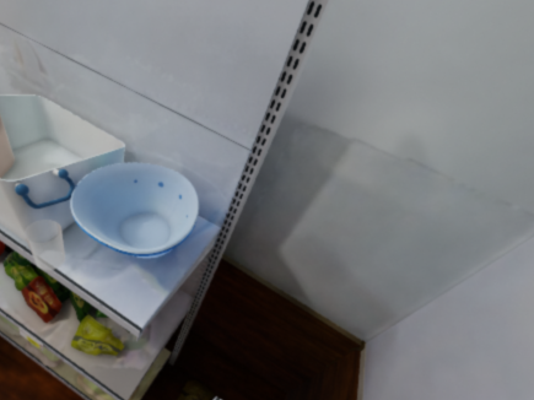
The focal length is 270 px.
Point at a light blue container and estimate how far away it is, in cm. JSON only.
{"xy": [143, 193], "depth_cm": 64.0}
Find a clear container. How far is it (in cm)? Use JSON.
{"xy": [41, 232], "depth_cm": 50.6}
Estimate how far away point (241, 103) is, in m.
0.521
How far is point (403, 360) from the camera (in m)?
0.810
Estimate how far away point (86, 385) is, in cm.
113.8
